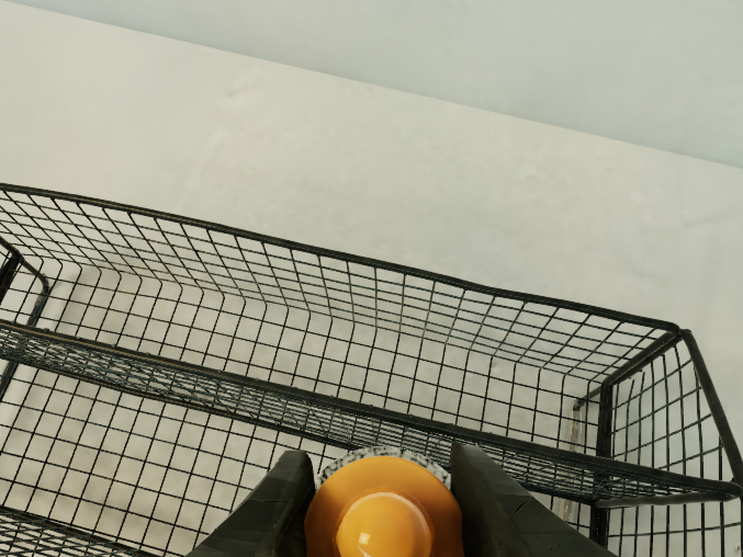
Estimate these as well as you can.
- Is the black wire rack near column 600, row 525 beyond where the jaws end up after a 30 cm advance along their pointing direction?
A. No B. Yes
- A. No
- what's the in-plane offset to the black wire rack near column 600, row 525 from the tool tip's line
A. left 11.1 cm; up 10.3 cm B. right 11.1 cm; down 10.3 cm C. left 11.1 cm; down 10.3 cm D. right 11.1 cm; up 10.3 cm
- B. right 11.1 cm; down 10.3 cm
